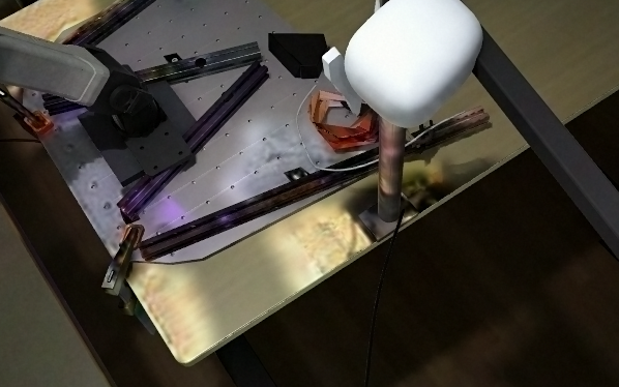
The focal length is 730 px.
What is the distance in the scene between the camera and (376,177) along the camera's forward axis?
1.05m

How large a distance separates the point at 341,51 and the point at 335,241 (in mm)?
331

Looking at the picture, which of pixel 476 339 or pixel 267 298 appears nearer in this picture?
pixel 267 298

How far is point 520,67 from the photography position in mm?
1124

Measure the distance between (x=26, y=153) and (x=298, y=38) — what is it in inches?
50.85

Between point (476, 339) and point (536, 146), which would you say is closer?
point (536, 146)

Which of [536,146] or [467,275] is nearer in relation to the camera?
[536,146]

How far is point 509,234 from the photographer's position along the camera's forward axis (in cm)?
191.3

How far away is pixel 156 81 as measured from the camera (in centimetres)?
111.8

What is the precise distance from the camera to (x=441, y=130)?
3.401 feet

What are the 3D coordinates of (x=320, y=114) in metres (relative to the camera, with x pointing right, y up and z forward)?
(0.016, 0.117, 1.078)

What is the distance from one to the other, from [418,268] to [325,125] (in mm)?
921

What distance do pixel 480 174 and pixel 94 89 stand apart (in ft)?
1.76

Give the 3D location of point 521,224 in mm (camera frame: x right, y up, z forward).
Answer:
(566, -82, 1925)

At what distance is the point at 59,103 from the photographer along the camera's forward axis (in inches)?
43.50

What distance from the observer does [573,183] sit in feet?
1.61

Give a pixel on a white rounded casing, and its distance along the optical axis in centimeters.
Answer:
(431, 29), 51.8 centimeters

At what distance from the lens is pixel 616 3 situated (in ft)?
3.84
